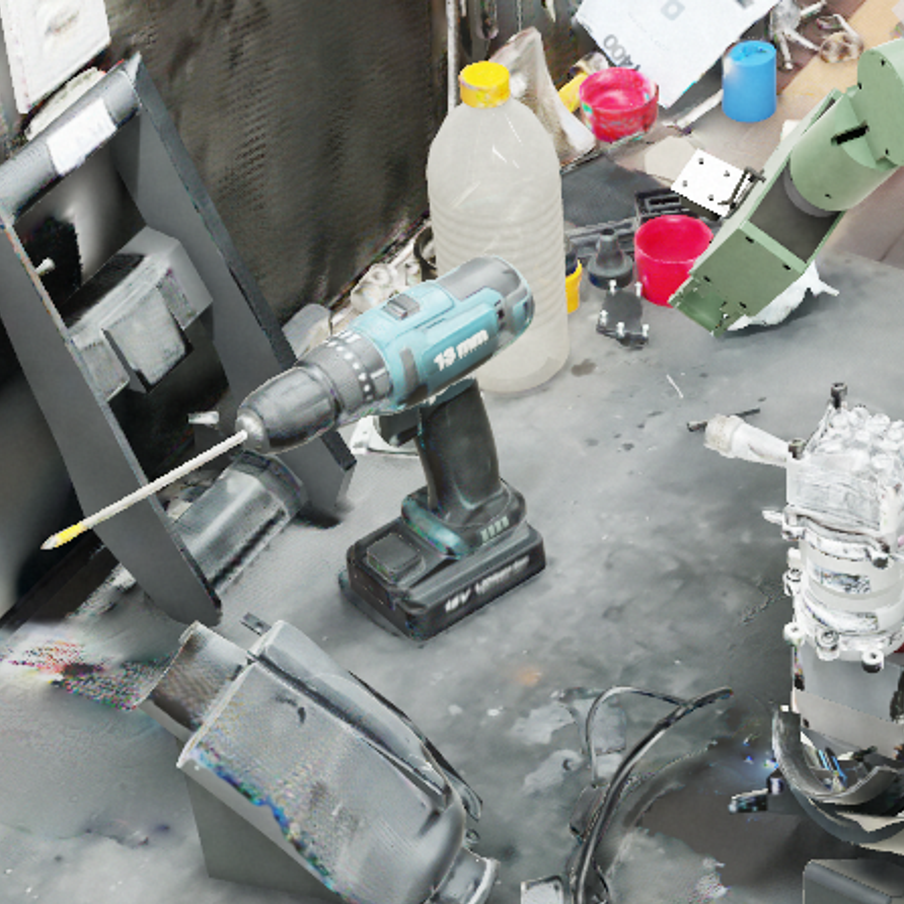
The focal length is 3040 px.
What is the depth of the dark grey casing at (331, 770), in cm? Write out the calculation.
Physical size ≈ 12.7 cm
Edge pixels: (243, 883), (388, 699)
Size in the image = √((388 - 243)² + (883 - 699)²) = 234 px
Depth = focal length · physical size / size in the image = 3040 · 12.7 / 234 = 165.0 cm
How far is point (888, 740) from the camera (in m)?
1.647
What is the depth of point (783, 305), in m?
1.976
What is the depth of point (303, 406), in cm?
162.3
